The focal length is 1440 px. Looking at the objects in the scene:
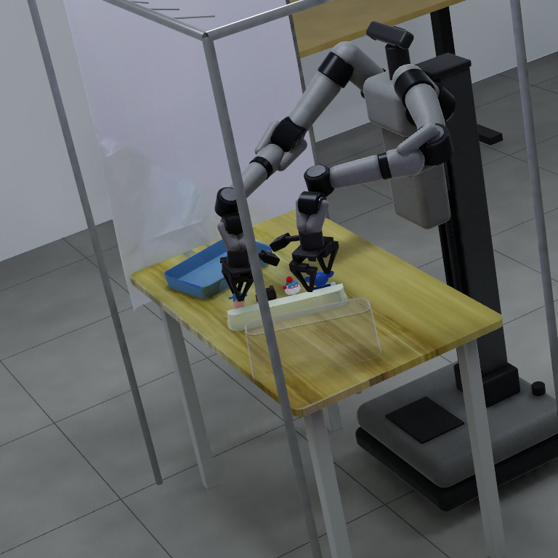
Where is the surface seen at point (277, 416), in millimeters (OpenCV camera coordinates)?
(-6, 453, 4734)

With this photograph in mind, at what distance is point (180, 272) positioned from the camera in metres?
4.061

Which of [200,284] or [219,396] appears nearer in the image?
[200,284]

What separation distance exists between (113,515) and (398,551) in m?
0.932

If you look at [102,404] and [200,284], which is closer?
[200,284]

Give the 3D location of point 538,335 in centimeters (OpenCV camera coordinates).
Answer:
(88.1, 19.2, 489.3)

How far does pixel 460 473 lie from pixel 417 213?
0.740 m

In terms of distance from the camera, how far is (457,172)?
389.7cm

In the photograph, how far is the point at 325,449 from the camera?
3.466 m

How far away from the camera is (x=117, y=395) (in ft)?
16.583

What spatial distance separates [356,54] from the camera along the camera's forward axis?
3.833 meters

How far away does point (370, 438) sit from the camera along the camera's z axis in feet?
14.161

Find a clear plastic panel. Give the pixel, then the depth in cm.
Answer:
[321, 342], 344.0 cm

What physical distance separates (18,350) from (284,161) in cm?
205.0

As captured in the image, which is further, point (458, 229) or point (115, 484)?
point (115, 484)

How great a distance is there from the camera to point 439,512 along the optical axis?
4.110 meters

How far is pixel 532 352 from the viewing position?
189.08 inches

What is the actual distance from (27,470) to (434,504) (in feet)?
4.697
